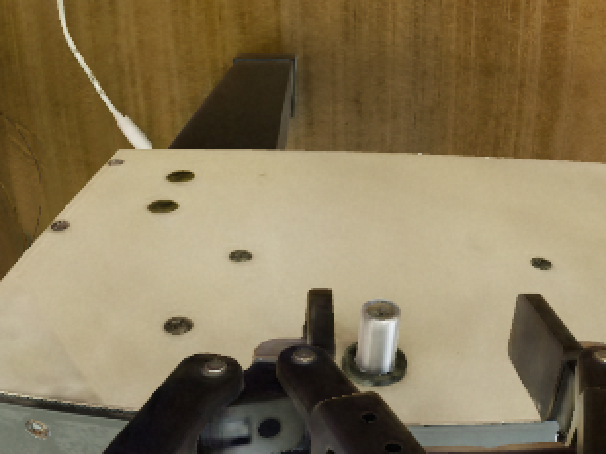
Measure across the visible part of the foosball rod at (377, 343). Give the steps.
Real size: about 3.0 cm
Endpoints: (375, 373), (381, 299)
Size in pixels = sqrt((381 - 375)^2 + (373 - 299)^2) = 74 px
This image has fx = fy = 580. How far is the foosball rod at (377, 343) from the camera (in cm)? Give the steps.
Depth = focal length * real size / size in pixels = 580 * 3.0 / 74 = 23.5 cm
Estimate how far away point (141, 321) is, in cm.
25.8
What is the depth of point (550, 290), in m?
0.277
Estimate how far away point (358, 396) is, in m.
0.097
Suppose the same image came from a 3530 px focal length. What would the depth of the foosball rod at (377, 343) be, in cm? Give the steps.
Depth = focal length * real size / size in pixels = 3530 * 3.0 / 74 = 143.1 cm
